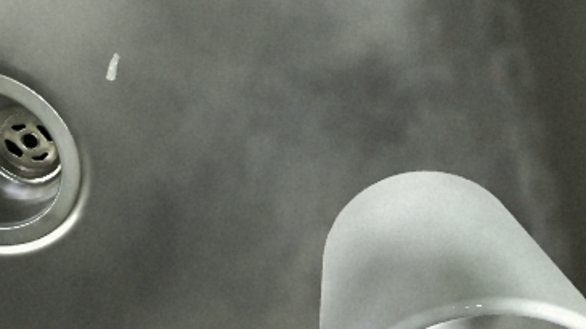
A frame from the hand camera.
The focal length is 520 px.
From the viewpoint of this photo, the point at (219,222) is 33.1 cm away.
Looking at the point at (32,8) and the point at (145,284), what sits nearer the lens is the point at (32,8).
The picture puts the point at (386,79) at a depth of 29.5 cm.
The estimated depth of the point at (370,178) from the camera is 31.4 cm.
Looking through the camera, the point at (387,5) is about 28.2 cm away.
